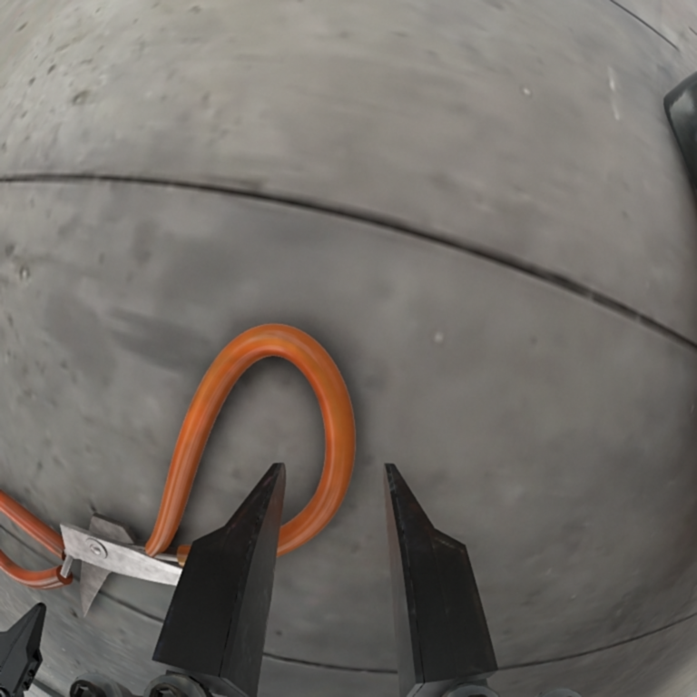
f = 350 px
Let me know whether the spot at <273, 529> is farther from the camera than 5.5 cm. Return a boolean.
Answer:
True
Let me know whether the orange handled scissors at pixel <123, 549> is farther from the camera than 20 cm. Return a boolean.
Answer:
False
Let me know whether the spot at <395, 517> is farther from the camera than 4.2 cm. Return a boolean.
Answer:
True
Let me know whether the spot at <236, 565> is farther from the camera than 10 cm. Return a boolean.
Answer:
False
